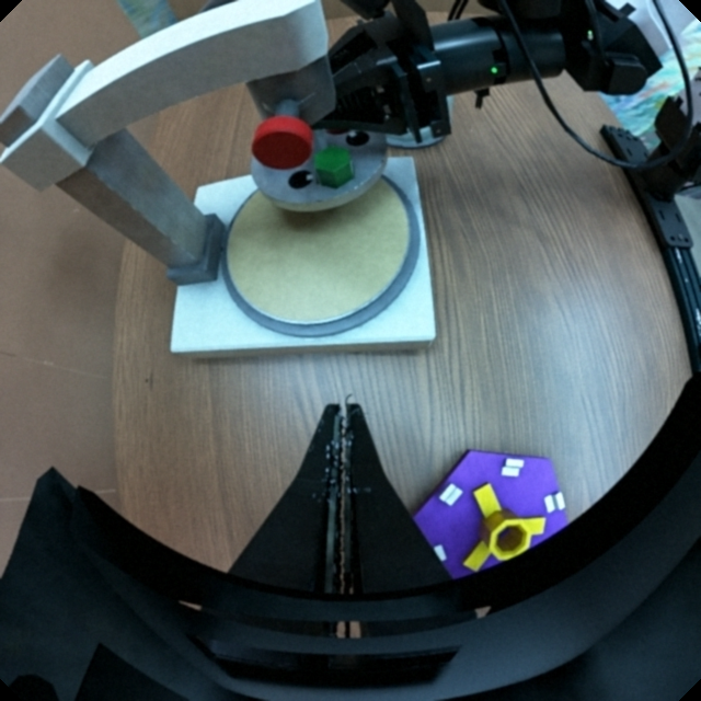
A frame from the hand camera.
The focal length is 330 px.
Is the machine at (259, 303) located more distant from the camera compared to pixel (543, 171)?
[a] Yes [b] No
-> [b]
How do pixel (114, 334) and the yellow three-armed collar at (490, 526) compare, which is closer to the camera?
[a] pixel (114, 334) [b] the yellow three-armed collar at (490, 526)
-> [b]
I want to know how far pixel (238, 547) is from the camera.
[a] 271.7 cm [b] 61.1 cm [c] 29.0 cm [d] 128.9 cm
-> [c]
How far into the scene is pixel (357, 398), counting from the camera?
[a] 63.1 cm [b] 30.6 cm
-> [b]
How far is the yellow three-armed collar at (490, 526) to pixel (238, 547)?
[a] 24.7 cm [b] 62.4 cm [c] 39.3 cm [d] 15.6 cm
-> [a]
